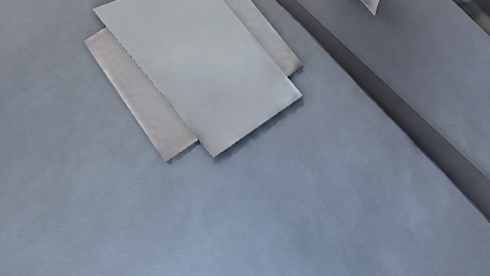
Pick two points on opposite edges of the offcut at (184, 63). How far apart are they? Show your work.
Real size ≈ 14.2 cm
Endpoints: (155, 87), (239, 19)
Apparent size = sqrt((239 - 155)^2 + (87 - 19)^2) = 108 px
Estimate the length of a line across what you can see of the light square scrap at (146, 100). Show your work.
Real size ≈ 19.3 cm
Endpoints: (98, 31), (182, 152)
Apparent size = sqrt((182 - 98)^2 + (152 - 31)^2) = 147 px
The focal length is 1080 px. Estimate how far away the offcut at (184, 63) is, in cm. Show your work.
Distance from the camera = focal length * real size / apparent size = 1080 * 14.2 / 108 = 142.0 cm
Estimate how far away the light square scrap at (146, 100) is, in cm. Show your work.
Distance from the camera = focal length * real size / apparent size = 1080 * 19.3 / 147 = 141.8 cm
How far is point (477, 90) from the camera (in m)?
1.45
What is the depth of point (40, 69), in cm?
135.4
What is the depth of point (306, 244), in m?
1.31
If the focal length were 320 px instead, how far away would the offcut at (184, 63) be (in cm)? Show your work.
Distance from the camera = focal length * real size / apparent size = 320 * 14.2 / 108 = 42.1 cm
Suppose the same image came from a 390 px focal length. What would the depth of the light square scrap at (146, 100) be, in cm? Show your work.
Distance from the camera = focal length * real size / apparent size = 390 * 19.3 / 147 = 51.2 cm
